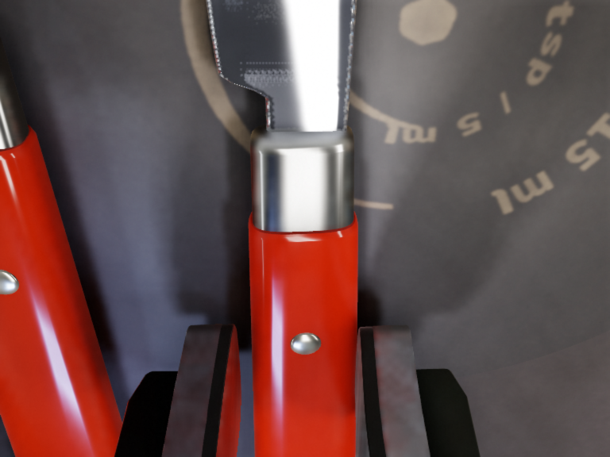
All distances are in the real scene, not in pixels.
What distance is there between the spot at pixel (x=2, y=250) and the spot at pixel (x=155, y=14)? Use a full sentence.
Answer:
The real-world distance between the spot at pixel (x=2, y=250) and the spot at pixel (x=155, y=14) is approximately 3.6 cm.
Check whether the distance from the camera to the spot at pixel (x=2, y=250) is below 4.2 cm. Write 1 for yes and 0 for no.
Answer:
0
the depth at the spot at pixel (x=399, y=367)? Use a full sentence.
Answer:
Relative to the camera, the spot at pixel (x=399, y=367) sits at a depth of 9.8 cm.
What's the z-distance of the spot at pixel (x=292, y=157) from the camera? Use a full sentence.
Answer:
The range from the camera to the spot at pixel (x=292, y=157) is 8.8 cm.
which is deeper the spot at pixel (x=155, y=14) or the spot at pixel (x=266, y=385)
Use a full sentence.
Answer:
Between the spot at pixel (x=155, y=14) and the spot at pixel (x=266, y=385), the greater distance from the camera belongs to the spot at pixel (x=266, y=385).
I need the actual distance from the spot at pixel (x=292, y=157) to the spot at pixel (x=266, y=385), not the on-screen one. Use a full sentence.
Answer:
In the real scene, the spot at pixel (x=292, y=157) and the spot at pixel (x=266, y=385) are separated by 4.1 cm, point to point.
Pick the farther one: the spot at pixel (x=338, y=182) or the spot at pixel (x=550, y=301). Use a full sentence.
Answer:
Depth comparison of the spot at pixel (x=338, y=182) and the spot at pixel (x=550, y=301): the farther is the spot at pixel (x=550, y=301).
